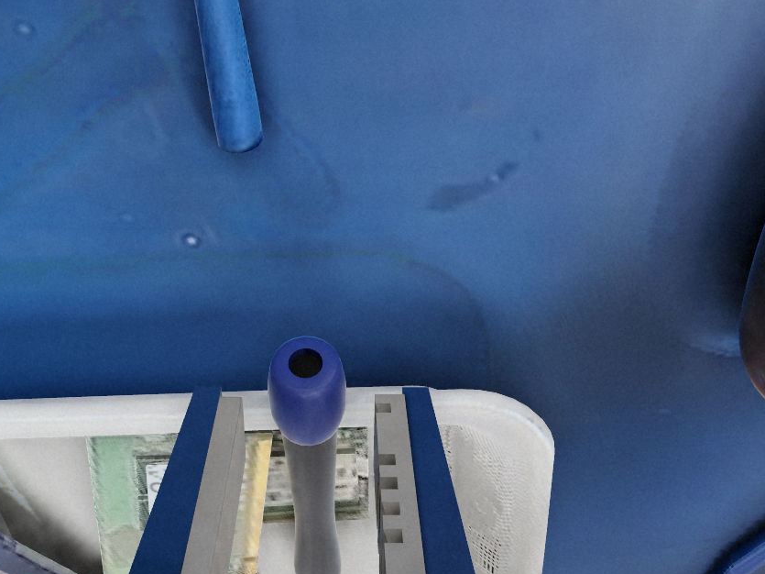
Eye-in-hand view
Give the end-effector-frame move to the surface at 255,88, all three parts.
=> Left by 0.8 centimeters, up by 4.3 centimeters, forward by 2.0 centimeters
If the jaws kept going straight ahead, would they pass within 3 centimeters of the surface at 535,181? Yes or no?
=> No
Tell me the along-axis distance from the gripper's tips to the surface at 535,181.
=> 2.7 centimeters
